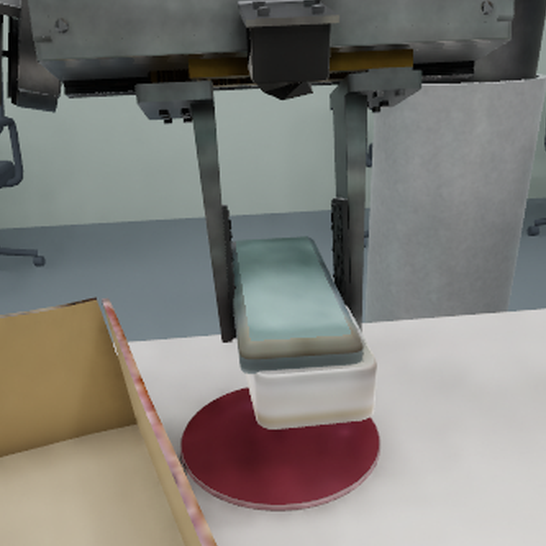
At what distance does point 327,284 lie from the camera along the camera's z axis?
0.23 metres

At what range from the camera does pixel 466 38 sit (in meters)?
0.21

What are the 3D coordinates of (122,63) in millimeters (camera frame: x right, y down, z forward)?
(-53, -72, 213)

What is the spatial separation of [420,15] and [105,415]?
207 millimetres

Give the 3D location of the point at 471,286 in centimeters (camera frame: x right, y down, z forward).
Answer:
(19.9, 1.6, 58.6)

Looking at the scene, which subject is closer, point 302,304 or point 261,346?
point 261,346

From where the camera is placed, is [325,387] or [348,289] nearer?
[325,387]

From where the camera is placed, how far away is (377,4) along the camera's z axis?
0.690 feet

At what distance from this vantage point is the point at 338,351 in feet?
0.61

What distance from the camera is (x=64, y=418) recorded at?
255 millimetres

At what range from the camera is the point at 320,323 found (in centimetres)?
19.6

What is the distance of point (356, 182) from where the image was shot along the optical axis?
225 mm

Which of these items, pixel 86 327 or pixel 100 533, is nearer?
pixel 100 533

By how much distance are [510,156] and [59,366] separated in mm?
456

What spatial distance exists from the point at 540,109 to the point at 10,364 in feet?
1.69

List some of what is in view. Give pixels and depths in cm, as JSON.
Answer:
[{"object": "green eraser", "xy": [312, 335], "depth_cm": 18.9}]

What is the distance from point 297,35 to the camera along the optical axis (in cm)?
17.9

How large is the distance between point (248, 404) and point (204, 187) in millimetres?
115
